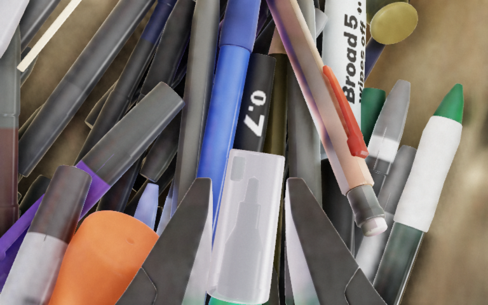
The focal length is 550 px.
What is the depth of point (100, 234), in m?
0.138
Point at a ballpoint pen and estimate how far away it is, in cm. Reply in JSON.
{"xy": [433, 154], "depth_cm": 16.3}
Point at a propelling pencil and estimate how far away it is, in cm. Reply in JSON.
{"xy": [351, 165], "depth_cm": 14.5}
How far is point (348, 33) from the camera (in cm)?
18.5
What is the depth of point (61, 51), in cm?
19.4
